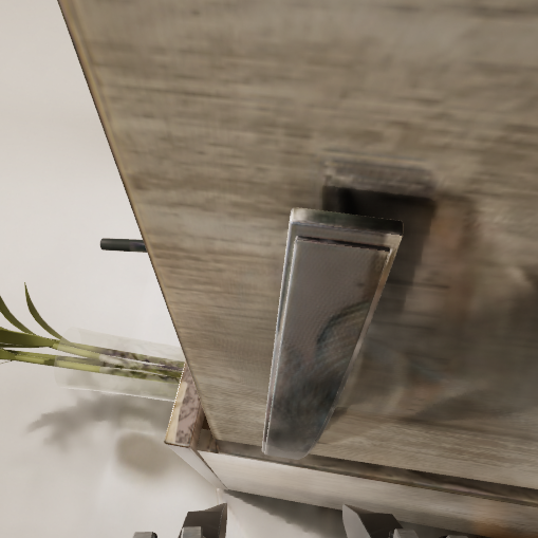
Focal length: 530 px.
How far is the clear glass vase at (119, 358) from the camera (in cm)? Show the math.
Actual size ≈ 7.2 cm
Opposite edges: (115, 393), (123, 336)
Apparent size = √((123 - 115)² + (393 - 336)²) = 58 px
Distance = focal length × actual size / apparent size = 530 × 7.2 / 58 = 65.8 cm
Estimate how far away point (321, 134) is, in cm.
9.7
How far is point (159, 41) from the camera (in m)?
0.085
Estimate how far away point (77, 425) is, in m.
0.770
